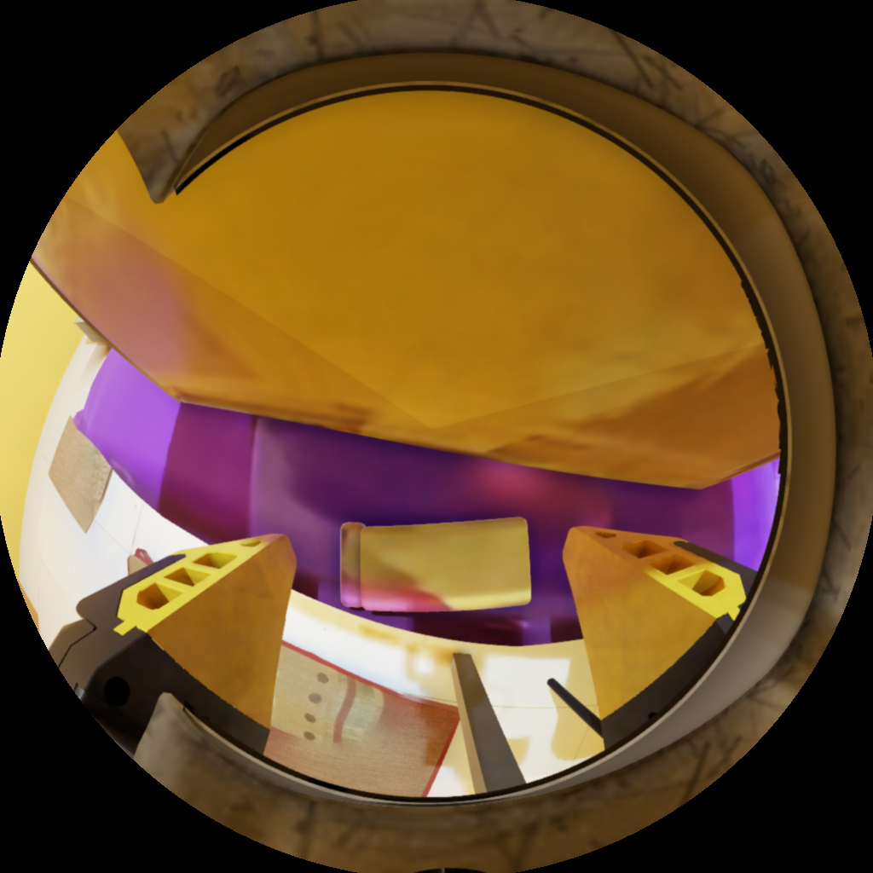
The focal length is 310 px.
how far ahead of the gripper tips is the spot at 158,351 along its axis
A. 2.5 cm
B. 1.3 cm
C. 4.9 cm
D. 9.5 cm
A
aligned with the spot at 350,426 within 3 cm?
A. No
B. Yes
A
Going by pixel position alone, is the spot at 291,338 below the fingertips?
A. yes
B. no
B
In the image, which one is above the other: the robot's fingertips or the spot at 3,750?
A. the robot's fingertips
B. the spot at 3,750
A
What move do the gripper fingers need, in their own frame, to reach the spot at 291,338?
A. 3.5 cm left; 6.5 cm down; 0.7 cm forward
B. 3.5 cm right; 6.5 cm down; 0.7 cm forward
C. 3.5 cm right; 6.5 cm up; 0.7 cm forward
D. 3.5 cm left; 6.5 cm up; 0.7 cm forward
D
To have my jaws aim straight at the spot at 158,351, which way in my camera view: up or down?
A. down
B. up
B
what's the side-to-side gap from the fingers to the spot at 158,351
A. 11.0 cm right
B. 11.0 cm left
B
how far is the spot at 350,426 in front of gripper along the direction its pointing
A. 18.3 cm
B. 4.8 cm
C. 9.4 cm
B
